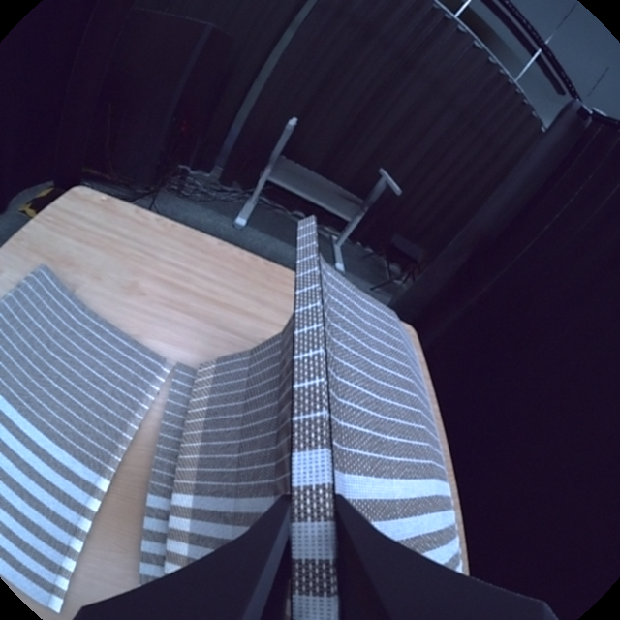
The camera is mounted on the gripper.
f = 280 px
Does pixel [108, 119] fall at a range of less than 200 centimeters from the camera?
Yes
Relative to the camera, is pixel [420, 318] nearer than pixel [162, 259]?
No
Need depth of pixel [455, 438] from the camera. I need it in centimeters. No need to be exact. Number only.
132
From the camera, how far is pixel [100, 283], in centimeters? No need to be exact. Number only.
30
